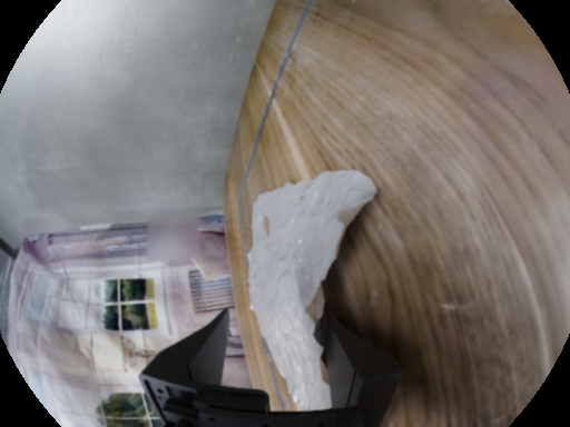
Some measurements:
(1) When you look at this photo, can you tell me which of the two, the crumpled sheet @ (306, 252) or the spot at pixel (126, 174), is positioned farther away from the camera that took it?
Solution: The more distant is the spot at pixel (126, 174).
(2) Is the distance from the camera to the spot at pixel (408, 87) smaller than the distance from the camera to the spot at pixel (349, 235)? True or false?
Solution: True.
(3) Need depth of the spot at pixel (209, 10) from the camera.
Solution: 27.8 cm or so.
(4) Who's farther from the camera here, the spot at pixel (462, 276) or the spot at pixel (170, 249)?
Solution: The spot at pixel (170, 249) is farther.
